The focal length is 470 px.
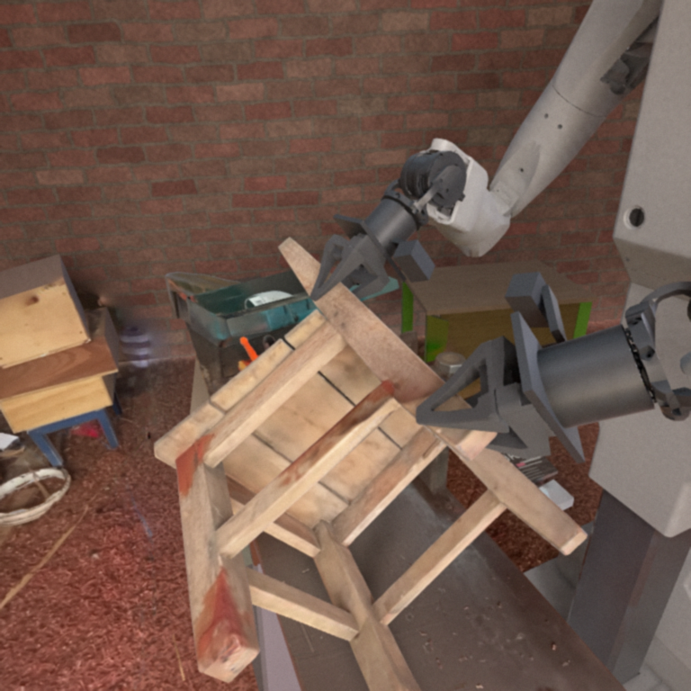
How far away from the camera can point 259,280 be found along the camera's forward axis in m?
1.522

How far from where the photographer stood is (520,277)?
0.382 metres

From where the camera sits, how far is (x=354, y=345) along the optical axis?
1.562ft

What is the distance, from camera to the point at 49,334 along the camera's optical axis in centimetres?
170.9

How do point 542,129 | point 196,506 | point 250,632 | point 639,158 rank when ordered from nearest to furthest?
1. point 250,632
2. point 196,506
3. point 639,158
4. point 542,129

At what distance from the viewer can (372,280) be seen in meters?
0.577

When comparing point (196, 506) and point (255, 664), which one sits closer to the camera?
point (196, 506)

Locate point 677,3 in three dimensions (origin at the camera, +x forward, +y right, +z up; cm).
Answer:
(53.5, 37.6, 38.7)

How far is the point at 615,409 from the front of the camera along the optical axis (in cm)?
29.4

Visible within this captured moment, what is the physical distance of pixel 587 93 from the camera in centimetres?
74.9

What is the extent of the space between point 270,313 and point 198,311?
15.57 inches

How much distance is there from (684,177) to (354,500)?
1.925 feet

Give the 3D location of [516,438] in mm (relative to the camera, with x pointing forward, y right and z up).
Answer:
(343, 123, -67)

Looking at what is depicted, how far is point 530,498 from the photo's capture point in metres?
0.514

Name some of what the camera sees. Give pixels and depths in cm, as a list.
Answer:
- light brown wooden chair [305,427]: 58.7 cm
- white ring [55,500]: 188.5 cm

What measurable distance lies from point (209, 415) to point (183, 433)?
0.035 m

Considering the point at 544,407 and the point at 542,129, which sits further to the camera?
the point at 542,129

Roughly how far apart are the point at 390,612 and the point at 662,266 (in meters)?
0.568
